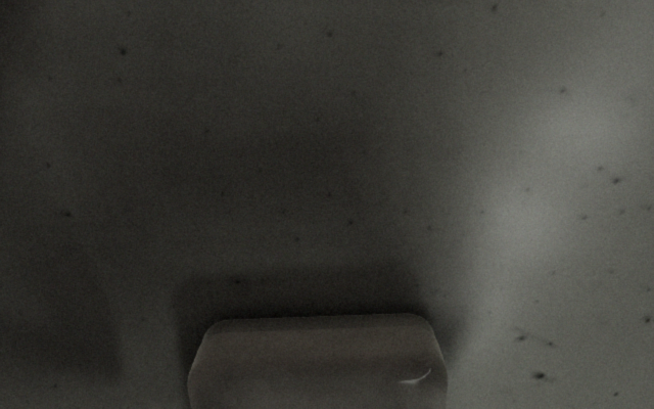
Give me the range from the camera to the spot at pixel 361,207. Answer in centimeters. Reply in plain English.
Along the camera's viewing axis, the spot at pixel 361,207 is 9.5 cm out.
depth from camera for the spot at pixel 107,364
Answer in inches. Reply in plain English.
From the viewpoint of this photo, the spot at pixel 107,364 is 4.3 in away.
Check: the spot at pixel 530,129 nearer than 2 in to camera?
No.
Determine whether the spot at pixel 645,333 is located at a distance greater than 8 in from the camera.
No.
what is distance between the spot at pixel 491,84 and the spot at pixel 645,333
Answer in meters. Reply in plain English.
A string stretched from the spot at pixel 491,84 to the spot at pixel 645,333 would measure 0.074 m.
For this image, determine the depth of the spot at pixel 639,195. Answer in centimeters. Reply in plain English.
The spot at pixel 639,195 appears at a camera distance of 9.4 cm.
